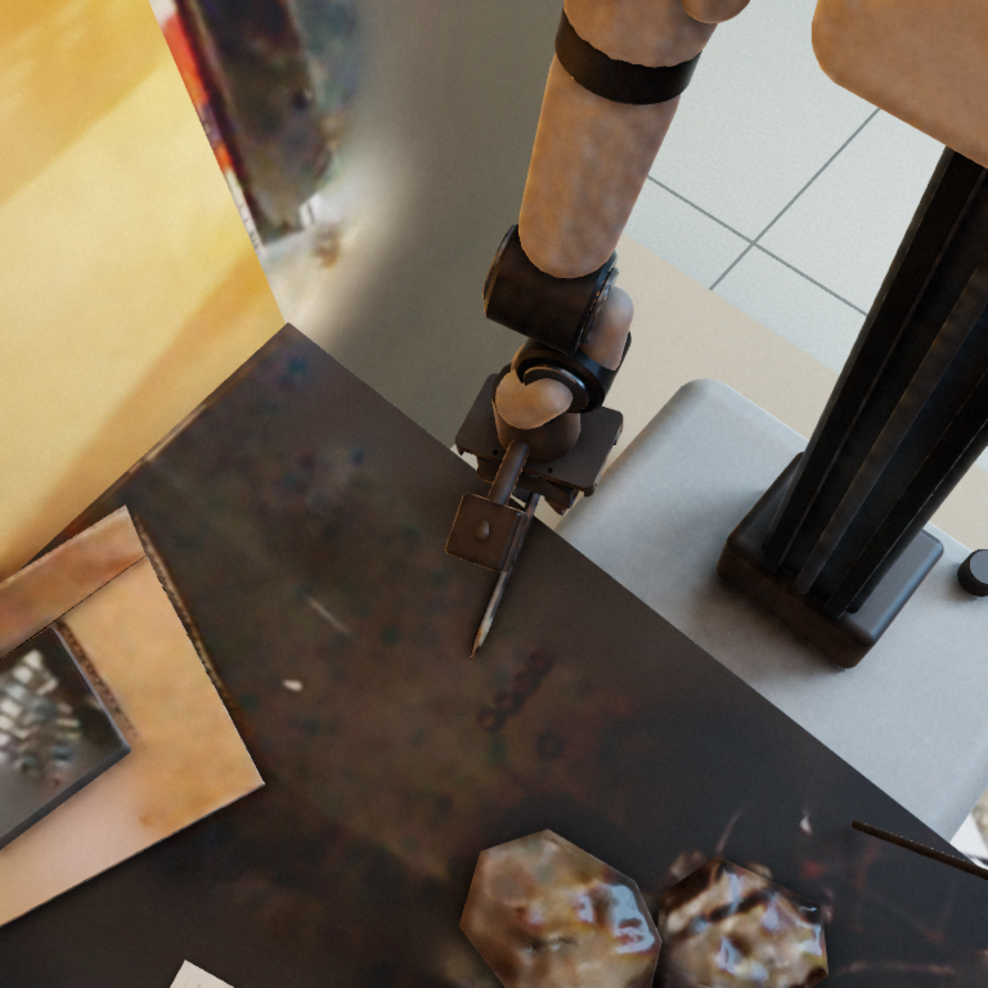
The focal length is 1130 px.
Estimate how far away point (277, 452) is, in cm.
88.3
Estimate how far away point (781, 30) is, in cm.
167.1
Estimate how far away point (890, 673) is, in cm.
106.0
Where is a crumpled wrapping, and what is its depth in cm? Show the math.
Position in the image: (525, 911)
Opposite edges: (464, 908), (647, 908)
Apparent size = 647 - 464 = 183 px
Real size ≈ 11.4 cm
Distance = focal length · real size / apparent size = 1130 · 11.4 / 183 = 70.4 cm
